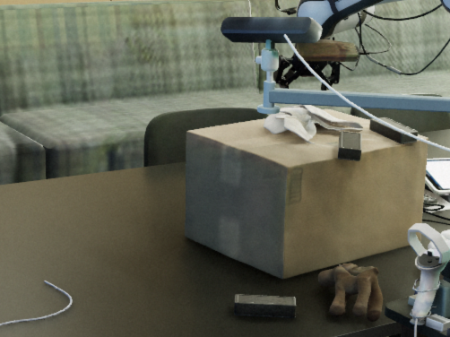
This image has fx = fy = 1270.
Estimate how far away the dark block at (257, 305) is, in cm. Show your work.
Actual size ~ 12.5 cm
Edges: (234, 304), (295, 307)
Size in pixels = sqrt((295 - 234)**2 + (307 - 304)**2) = 61 px
Depth = focal length * actual size / size in pixels = 1270 * 12.5 / 61 = 260.2 cm
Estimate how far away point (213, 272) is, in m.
2.835
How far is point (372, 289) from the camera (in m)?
2.655
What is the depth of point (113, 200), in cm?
326.7
